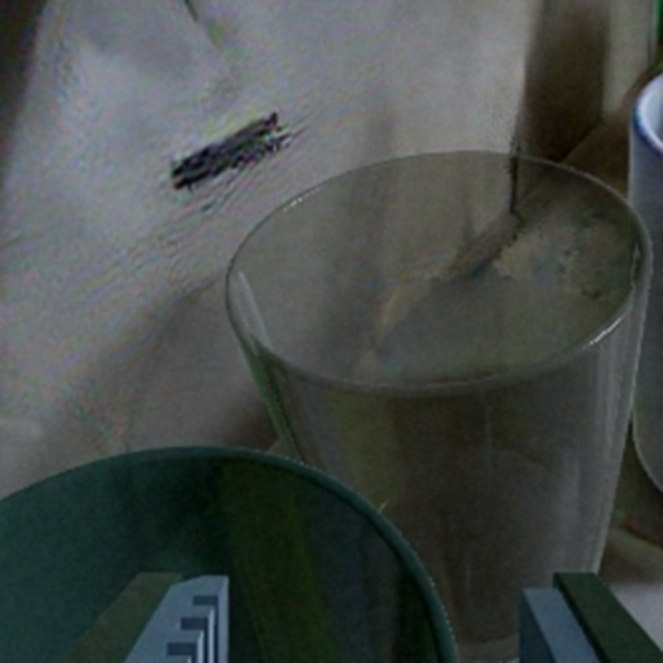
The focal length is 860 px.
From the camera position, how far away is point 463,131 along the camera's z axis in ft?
1.004

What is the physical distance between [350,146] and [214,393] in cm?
8.3

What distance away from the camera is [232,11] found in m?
0.206

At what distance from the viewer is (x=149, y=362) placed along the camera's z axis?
221mm

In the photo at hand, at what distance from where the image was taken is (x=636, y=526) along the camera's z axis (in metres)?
0.225

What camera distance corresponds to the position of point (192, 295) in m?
0.225

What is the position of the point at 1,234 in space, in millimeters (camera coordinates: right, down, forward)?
(-67, -20, 179)

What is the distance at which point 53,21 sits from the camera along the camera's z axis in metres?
0.172

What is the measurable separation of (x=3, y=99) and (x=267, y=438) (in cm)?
13.4

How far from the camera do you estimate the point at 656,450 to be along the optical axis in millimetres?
218

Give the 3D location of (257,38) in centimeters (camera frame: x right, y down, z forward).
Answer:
(-1.9, -7.5, 21.5)

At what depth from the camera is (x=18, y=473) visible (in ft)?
0.660

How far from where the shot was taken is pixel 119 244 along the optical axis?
0.202m

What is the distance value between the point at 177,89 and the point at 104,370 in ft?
0.227

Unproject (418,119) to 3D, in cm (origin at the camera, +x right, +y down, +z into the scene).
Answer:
(2.9, -7.1, 28.1)
